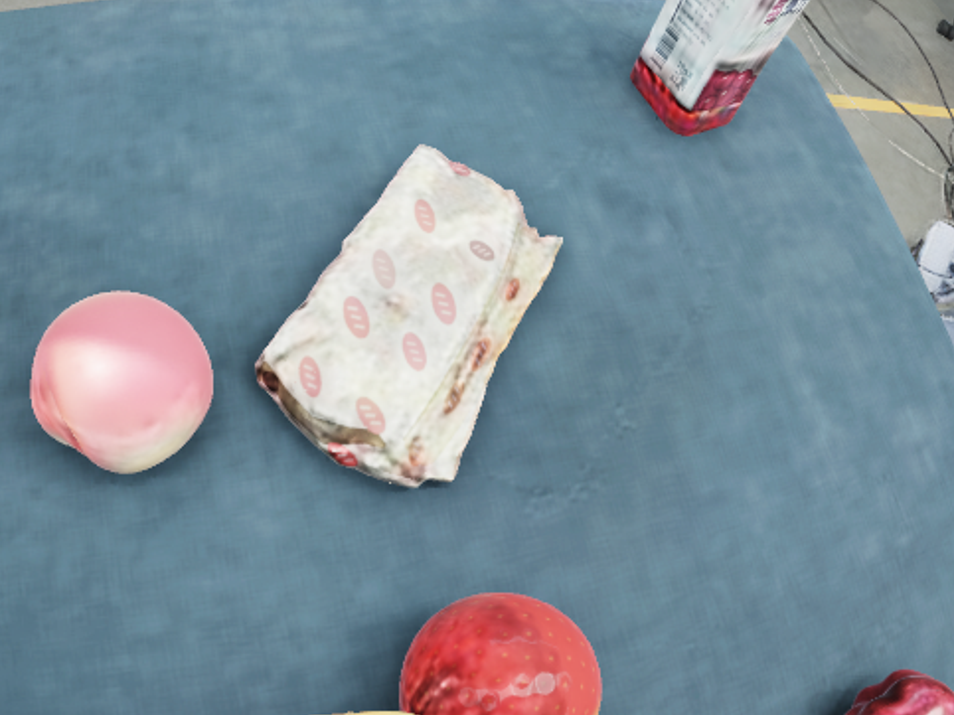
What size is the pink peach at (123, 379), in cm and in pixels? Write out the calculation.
Physical span ≈ 7.0 cm
Opposite edges: (45, 331), (199, 426)
Apparent span = √((199 − 45)² + (426 − 331)²) = 181 px
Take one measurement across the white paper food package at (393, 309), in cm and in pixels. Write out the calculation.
Physical span ≈ 8.7 cm
Opposite edges: (324, 272), (495, 365)
Apparent span = √((495 − 324)² + (365 − 272)²) = 195 px
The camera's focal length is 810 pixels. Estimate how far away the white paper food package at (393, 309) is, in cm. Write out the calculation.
Depth = focal length × physical span ÷ apparent span = 810 × 8.7 ÷ 195 = 36.1 cm
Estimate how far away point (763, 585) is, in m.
0.336
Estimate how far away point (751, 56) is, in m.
0.414
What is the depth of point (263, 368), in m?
0.338
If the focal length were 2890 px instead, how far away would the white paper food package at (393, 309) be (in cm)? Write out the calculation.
Depth = focal length × physical span ÷ apparent span = 2890 × 8.7 ÷ 195 = 128.9 cm
